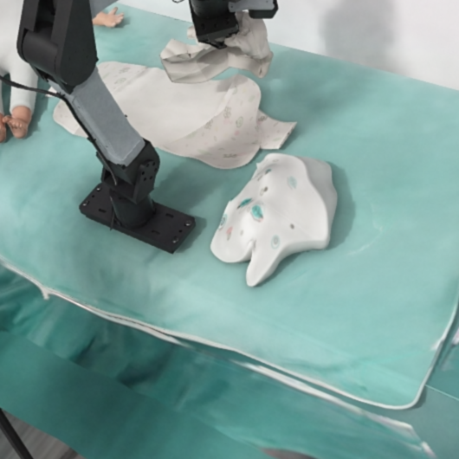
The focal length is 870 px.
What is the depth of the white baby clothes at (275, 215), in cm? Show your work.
Physical size ≈ 15.6 cm
Endpoints: (241, 191), (322, 249)
Size in the image = √((322 − 241)² + (249 − 191)²) = 100 px
Depth = focal length × physical size ÷ size in the image = 870 × 15.6 ÷ 100 = 135.7 cm
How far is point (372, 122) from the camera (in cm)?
148.2
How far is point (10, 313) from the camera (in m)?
1.55
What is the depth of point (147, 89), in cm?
165.6
